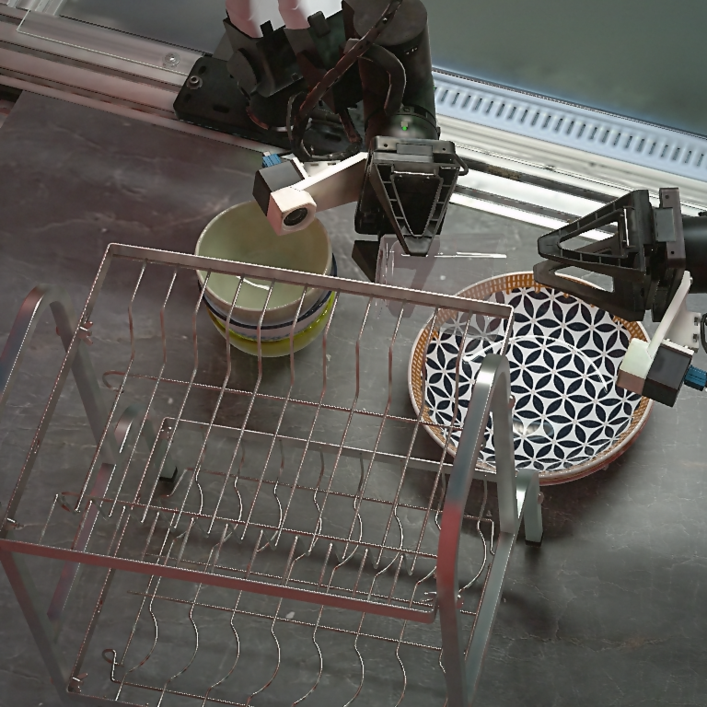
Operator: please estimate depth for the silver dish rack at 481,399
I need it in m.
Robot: Roughly 1.53 m.
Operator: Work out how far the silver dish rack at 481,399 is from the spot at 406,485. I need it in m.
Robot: Roughly 0.45 m.
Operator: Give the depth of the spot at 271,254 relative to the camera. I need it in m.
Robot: Roughly 2.05 m.
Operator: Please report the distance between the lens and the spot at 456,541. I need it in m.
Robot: Roughly 1.50 m.
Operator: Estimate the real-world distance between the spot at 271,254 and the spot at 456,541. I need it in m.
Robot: Roughly 0.60 m.
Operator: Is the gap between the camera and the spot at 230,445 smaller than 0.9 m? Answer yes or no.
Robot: No.
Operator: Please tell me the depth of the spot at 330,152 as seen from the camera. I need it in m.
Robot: Roughly 2.16 m.
